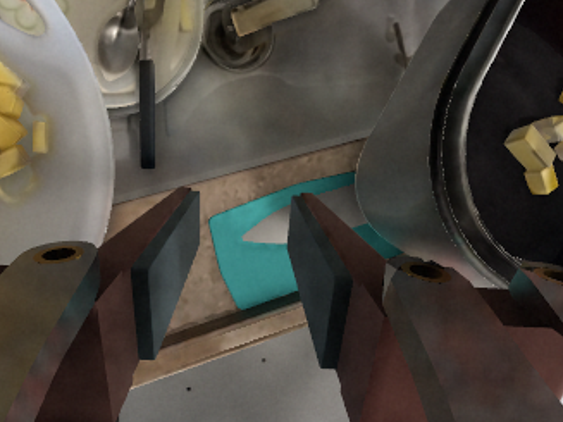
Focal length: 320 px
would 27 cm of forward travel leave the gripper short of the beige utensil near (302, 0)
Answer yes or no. yes
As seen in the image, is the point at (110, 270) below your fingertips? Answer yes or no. yes
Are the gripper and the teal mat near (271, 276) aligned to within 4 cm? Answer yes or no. no
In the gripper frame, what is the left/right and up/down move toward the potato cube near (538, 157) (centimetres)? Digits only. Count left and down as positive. [-21.4, -0.5]
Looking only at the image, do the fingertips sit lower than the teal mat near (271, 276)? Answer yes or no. no
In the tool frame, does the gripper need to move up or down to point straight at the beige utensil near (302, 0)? up
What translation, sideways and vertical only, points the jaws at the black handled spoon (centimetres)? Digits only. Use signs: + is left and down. [13.3, -10.5]
